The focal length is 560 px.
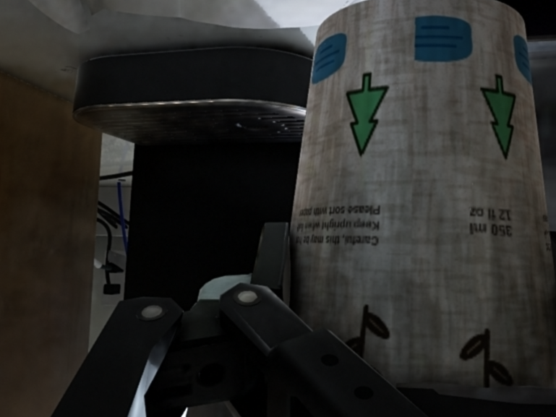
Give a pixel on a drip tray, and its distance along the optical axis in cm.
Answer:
(177,121), 41.2 cm

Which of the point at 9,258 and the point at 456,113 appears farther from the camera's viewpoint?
the point at 9,258

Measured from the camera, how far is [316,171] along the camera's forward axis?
0.472ft

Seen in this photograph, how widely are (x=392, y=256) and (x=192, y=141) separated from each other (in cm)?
37.5

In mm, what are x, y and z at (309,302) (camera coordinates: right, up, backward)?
(8, -23, -137)

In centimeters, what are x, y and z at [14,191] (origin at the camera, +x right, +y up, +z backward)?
(-20.9, 1.3, -46.3)

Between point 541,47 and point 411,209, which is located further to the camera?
point 541,47

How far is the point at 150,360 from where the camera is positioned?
0.10 m

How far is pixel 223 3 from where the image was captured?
0.29m

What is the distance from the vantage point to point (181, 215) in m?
0.49

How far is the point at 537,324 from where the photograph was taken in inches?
4.96

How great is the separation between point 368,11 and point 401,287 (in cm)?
6.9

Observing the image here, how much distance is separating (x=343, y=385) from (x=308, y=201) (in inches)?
2.54

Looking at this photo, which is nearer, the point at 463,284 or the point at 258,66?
the point at 463,284

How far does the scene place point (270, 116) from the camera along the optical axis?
0.38 metres

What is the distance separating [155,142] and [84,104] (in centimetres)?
10.2

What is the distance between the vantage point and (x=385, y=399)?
0.277 ft

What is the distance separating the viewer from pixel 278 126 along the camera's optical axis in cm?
40.6
